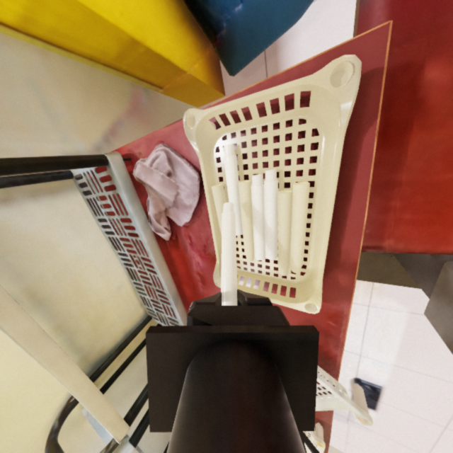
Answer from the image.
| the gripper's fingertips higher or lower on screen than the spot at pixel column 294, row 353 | higher |
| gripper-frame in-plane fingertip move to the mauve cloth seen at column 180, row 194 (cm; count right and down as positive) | [-9.9, -14.4] |
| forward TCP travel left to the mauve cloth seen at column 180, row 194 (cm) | 13.4 |
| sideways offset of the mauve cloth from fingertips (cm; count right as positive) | -9.9 |
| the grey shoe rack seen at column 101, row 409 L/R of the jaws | left |
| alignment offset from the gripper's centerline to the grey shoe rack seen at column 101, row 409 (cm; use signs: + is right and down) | [-24.5, 27.2] |
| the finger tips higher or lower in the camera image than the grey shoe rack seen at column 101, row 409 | higher |
